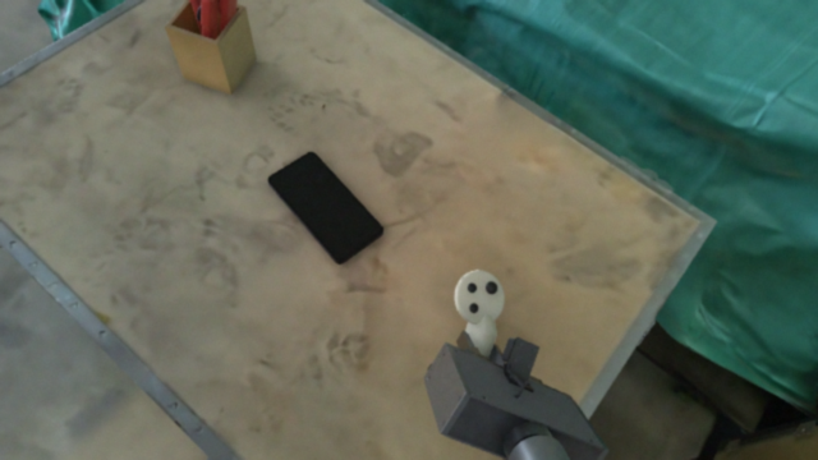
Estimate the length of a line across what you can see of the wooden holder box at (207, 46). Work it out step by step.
Physical size ≈ 12.0 cm
Opposite edges: (171, 44), (255, 50)
Size in pixels = √((255 - 171)² + (50 - 44)²) = 84 px
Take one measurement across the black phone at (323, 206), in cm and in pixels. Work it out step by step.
Physical size ≈ 8.0 cm
Opposite edges: (303, 225), (346, 187)
Size in pixels = √((346 - 303)² + (225 - 187)²) = 57 px
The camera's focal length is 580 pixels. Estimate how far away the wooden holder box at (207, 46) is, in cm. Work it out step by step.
Depth = focal length × physical size / size in pixels = 580 × 12.0 / 84 = 82.9 cm
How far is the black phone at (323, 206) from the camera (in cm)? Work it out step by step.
Depth = focal length × physical size / size in pixels = 580 × 8.0 / 57 = 81.4 cm
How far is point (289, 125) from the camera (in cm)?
84.4
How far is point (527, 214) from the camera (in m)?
0.805
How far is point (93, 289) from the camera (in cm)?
70.7
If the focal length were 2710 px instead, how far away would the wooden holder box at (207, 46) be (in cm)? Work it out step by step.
Depth = focal length × physical size / size in pixels = 2710 × 12.0 / 84 = 387.1 cm
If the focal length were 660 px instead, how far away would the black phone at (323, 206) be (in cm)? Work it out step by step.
Depth = focal length × physical size / size in pixels = 660 × 8.0 / 57 = 92.6 cm
